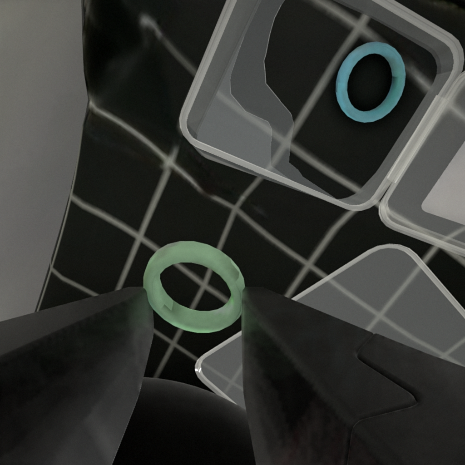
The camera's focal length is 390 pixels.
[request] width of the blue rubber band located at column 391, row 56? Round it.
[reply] 2 cm
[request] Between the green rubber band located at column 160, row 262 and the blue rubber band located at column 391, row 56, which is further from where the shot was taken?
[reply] the blue rubber band
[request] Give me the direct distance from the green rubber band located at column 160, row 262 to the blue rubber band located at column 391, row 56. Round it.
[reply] 8 cm
